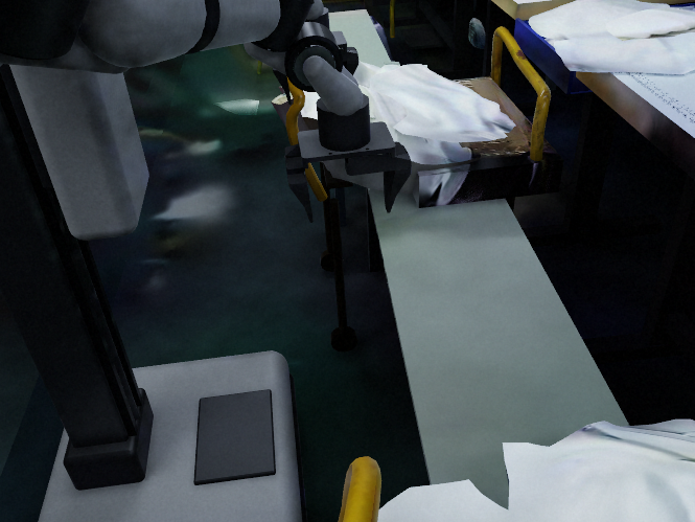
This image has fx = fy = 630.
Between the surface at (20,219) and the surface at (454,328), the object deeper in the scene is the surface at (454,328).
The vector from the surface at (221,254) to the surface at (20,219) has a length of 1203 millimeters.
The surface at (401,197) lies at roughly 1384 millimeters from the camera.
